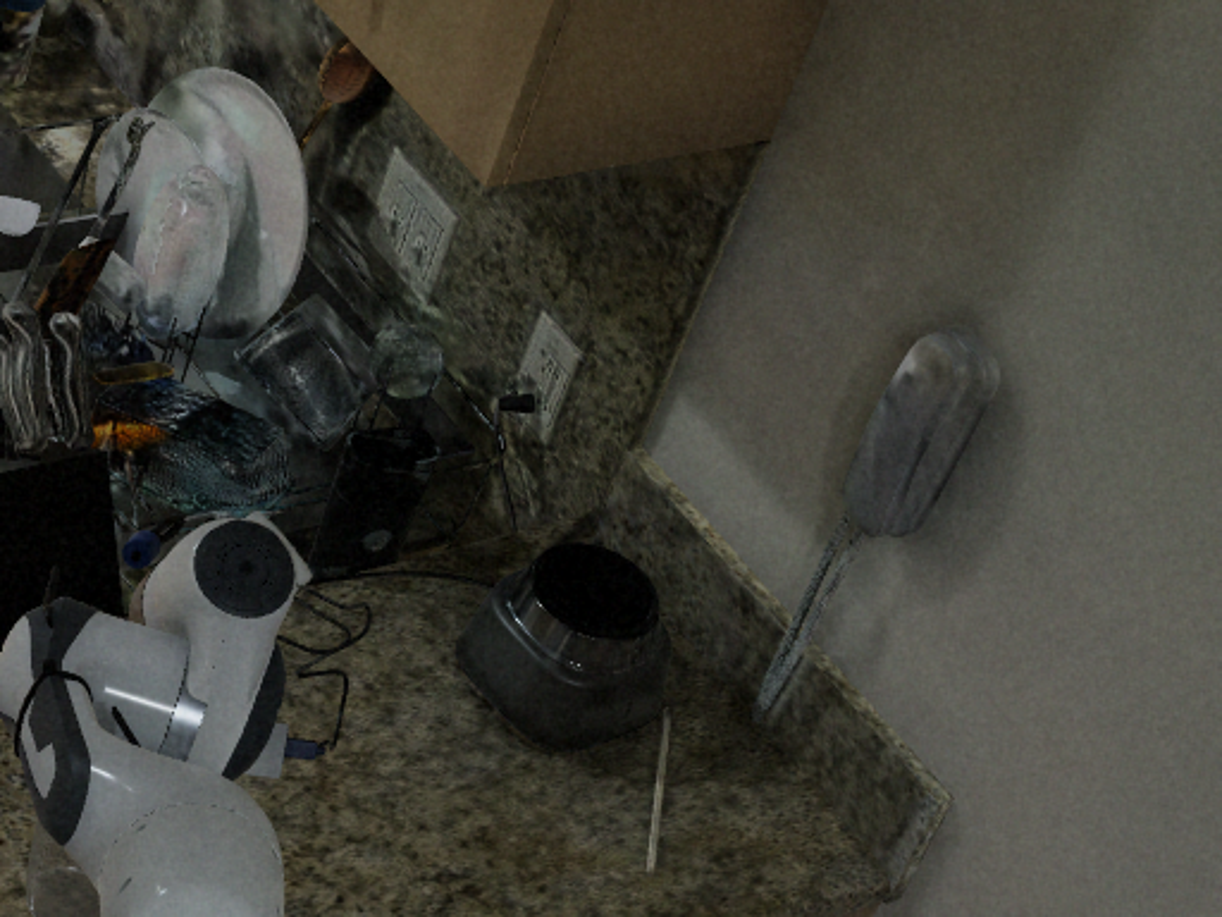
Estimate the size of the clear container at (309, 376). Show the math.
Physical size ≈ 11.7 cm
Edges: (274, 324), (357, 412)
Apparent size = √((357 − 274)² + (412 − 324)²) = 121 px
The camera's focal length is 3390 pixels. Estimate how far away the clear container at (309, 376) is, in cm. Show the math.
Depth = focal length × physical size ÷ apparent size = 3390 × 11.7 ÷ 121 = 327.8 cm
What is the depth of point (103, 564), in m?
2.981
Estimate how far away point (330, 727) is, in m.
2.946
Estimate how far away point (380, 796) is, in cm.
290.1
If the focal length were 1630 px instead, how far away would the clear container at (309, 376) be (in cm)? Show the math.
Depth = focal length × physical size ÷ apparent size = 1630 × 11.7 ÷ 121 = 157.6 cm
